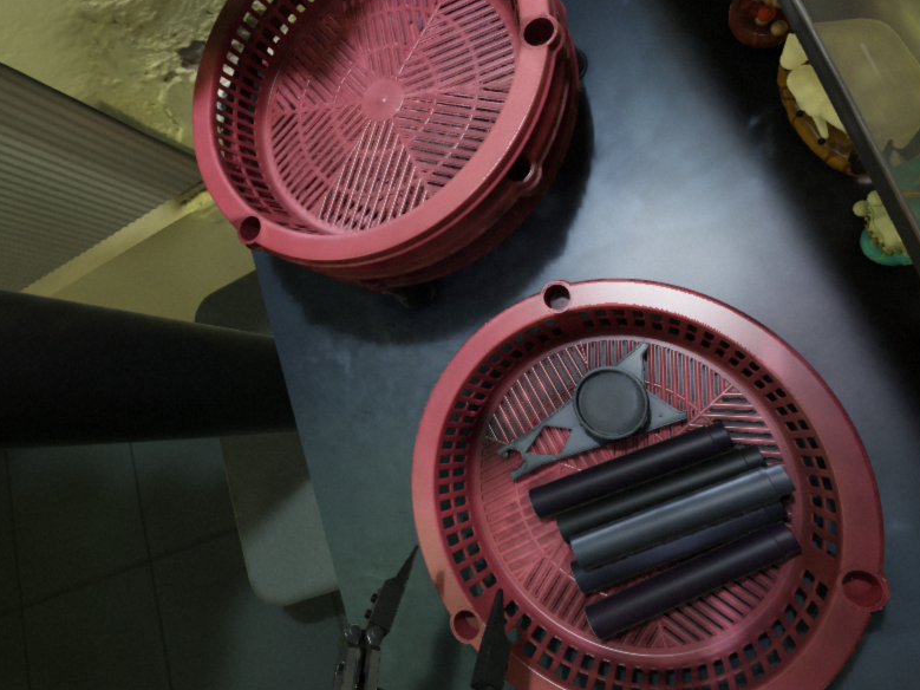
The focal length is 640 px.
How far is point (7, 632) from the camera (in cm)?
161.5
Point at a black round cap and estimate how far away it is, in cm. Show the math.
Position in the image: (612, 416)
Opposite edges: (573, 402), (649, 402)
Span in pixels = 649 - 573 = 76 px
Physical span: about 5.5 cm
Depth = focal length * physical span / span in pixels = 640 * 5.5 / 76 = 46.3 cm
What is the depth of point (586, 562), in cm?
46.5
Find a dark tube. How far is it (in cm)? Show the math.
Position in the image: (548, 493)
Opposite edges: (531, 505), (728, 433)
Span in pixels = sqrt((728 - 531)^2 + (505 - 433)^2) = 210 px
Physical span: about 15.5 cm
Depth = focal length * physical span / span in pixels = 640 * 15.5 / 210 = 47.2 cm
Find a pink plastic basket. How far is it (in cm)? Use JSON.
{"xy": [383, 27], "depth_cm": 55.6}
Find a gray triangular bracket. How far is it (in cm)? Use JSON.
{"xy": [575, 441], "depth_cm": 51.4}
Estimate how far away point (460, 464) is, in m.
0.537
